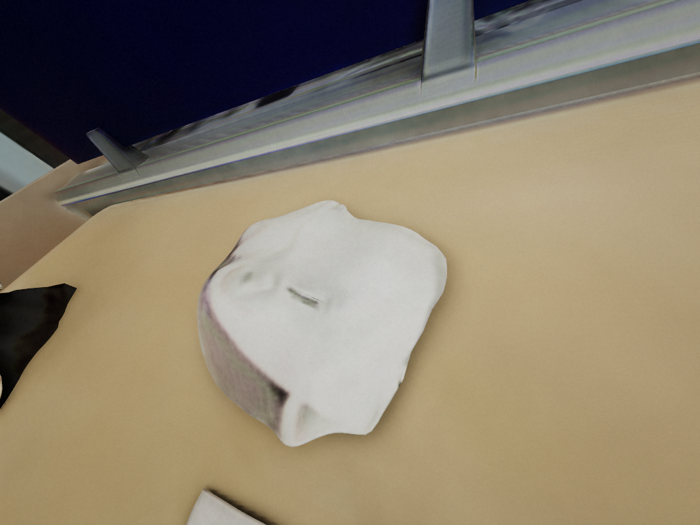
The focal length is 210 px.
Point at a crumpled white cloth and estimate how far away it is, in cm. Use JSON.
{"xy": [329, 366], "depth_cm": 11.8}
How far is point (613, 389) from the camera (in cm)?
10.1
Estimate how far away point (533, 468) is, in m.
0.09
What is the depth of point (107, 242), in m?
0.40
